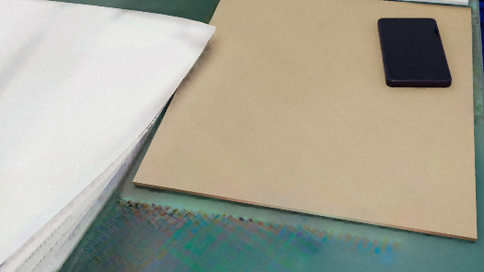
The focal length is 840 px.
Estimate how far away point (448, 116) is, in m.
0.965
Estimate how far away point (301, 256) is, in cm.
78.5
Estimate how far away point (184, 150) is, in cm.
91.8
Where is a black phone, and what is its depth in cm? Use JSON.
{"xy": [407, 60], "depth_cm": 105.4}
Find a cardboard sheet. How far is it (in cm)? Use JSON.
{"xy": [312, 101], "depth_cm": 99.6}
